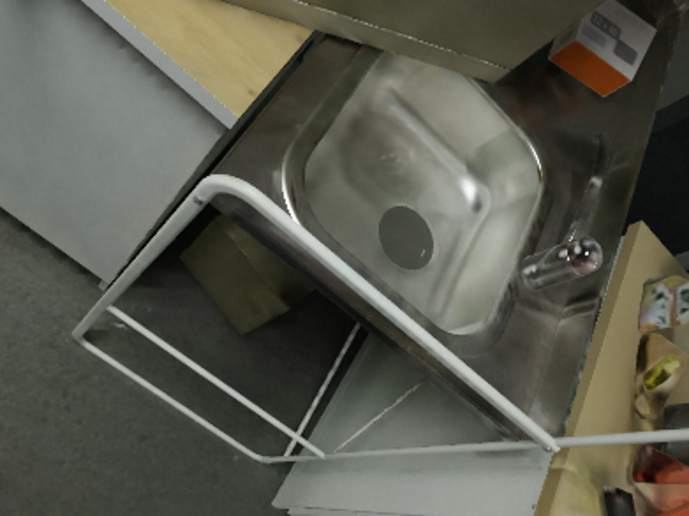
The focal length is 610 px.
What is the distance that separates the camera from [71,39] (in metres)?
0.79

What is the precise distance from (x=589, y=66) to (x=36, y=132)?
937 millimetres

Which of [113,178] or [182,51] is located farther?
[113,178]

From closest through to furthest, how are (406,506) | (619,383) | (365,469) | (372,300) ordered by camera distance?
(372,300)
(619,383)
(406,506)
(365,469)

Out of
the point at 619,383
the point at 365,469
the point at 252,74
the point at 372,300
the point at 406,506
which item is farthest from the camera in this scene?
the point at 365,469

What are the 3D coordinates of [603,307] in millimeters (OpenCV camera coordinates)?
(443, 87, 1026)

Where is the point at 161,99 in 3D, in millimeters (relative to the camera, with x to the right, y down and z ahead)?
(-231, -197, 801)

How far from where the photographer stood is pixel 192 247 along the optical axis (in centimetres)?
151.1

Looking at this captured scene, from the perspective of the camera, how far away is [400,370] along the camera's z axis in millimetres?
1477

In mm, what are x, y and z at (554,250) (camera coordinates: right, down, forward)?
(300, -8, 867)

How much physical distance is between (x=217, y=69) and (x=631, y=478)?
82.8 centimetres

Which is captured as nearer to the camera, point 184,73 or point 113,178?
point 184,73

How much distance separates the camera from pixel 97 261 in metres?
1.30

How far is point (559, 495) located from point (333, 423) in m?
0.83

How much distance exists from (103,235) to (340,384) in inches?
31.57

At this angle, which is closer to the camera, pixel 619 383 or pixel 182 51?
pixel 182 51

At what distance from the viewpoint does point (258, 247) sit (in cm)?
139.3

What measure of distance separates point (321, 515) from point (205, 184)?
35.13 inches

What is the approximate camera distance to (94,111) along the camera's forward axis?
890 millimetres

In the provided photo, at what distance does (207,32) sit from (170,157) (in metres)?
0.21

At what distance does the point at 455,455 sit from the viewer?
106.1 centimetres

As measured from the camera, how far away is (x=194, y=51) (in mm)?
722

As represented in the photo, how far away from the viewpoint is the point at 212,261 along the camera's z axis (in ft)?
4.88
